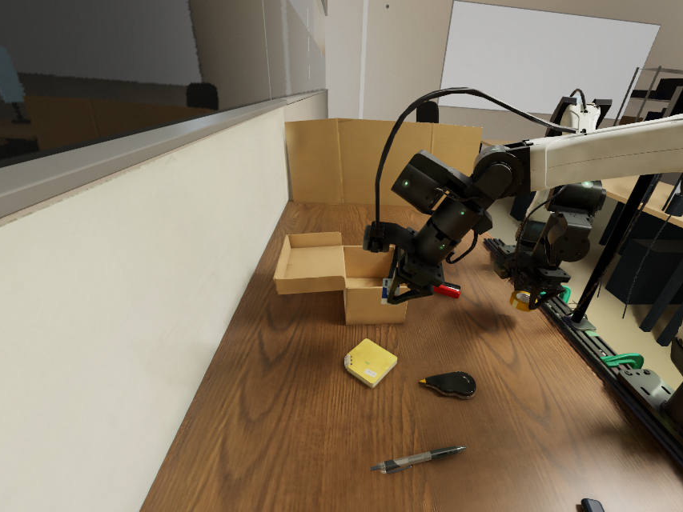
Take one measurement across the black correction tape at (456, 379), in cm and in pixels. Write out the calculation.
Physical span ~ 8.8 cm
Opposite edges: (425, 377), (476, 387)
Apparent span = sqrt((476 - 425)**2 + (387 - 377)**2) = 52 px
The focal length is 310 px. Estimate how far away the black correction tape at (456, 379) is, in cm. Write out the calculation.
Distance = focal length * physical span / apparent span = 310 * 8.8 / 52 = 52.5 cm
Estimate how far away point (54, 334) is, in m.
0.25
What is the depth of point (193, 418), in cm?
46.8
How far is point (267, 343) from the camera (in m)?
0.61
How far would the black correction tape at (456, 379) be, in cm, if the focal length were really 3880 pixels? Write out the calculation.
Distance = focal length * physical span / apparent span = 3880 * 8.8 / 52 = 656.6 cm
